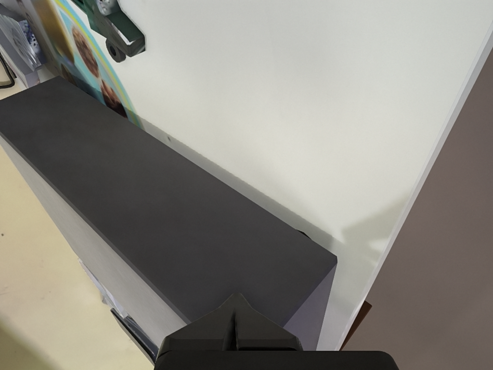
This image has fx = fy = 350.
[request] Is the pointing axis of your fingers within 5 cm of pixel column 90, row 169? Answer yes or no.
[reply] no
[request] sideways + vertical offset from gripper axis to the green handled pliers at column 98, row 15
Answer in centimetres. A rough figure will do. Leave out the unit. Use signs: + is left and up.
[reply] [10, 16]
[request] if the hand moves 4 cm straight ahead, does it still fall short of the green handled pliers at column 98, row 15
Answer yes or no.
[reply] yes
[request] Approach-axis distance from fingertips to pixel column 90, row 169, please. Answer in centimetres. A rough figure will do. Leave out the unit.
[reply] 10
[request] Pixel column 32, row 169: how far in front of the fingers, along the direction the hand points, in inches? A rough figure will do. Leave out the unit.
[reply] 5
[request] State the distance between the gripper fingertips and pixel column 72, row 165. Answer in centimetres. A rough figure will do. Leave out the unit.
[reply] 18
